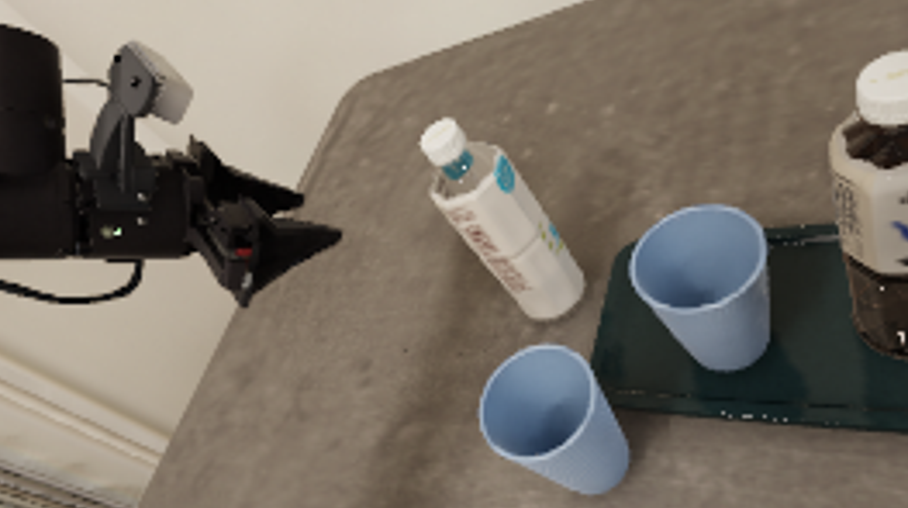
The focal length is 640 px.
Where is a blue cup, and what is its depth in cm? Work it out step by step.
Location: (564, 416)
Edge pixels: (490, 379), (628, 448)
Apparent span = sqrt((628 - 490)^2 + (448 - 379)^2) = 154 px
Real span: about 11.1 cm
Distance = focal length * real span / apparent span = 640 * 11.1 / 154 = 46.1 cm
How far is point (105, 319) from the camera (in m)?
1.276
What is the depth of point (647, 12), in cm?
74.9
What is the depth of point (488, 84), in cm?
84.4
